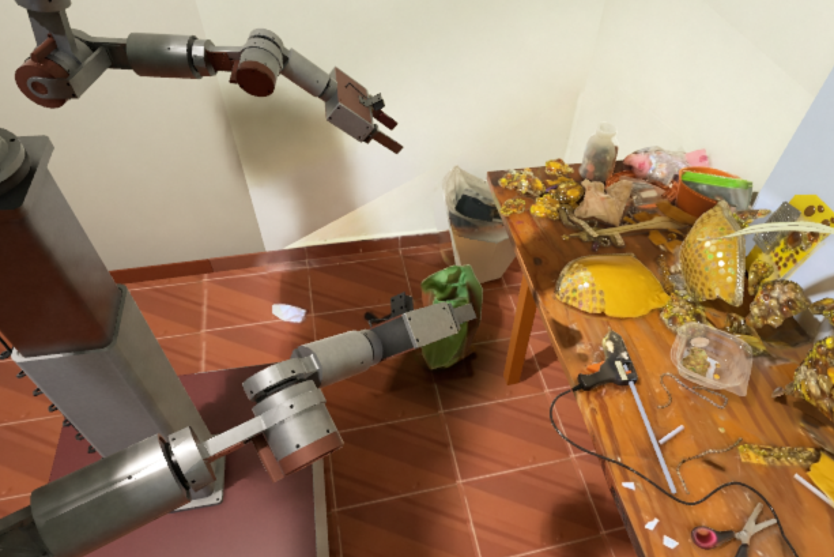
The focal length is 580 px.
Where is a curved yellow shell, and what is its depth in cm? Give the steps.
Location: (625, 275)
Edges: (555, 285), (661, 285)
Size in the image = 661 − 555 = 106 px
True size ≈ 21.7 cm
Depth = focal length × true size ÷ size in the image = 580 × 21.7 ÷ 106 = 118.7 cm
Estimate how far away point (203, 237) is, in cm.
205.5
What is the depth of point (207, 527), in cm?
127.9
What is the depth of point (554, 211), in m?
1.281
